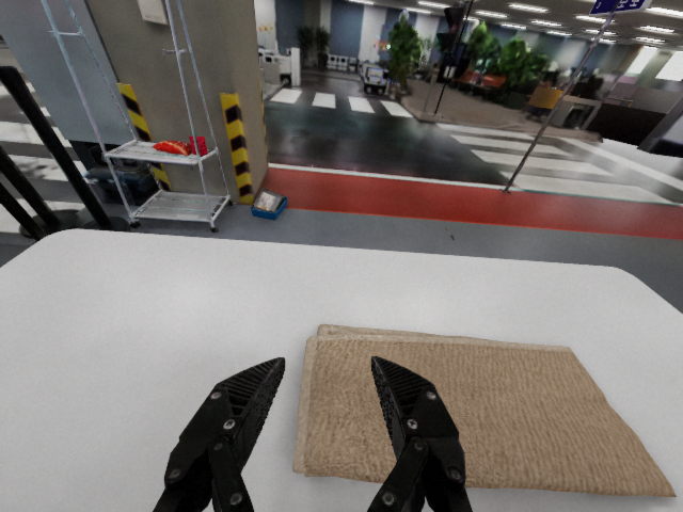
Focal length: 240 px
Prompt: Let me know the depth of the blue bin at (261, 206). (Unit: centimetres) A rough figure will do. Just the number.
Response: 192

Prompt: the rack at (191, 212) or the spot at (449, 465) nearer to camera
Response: spot at (449, 465)

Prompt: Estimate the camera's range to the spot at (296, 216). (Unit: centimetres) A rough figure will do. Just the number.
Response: 202

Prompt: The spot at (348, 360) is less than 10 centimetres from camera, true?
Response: No

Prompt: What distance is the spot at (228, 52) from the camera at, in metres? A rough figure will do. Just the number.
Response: 1.46

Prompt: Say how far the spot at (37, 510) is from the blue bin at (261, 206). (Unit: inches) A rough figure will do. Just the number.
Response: 73

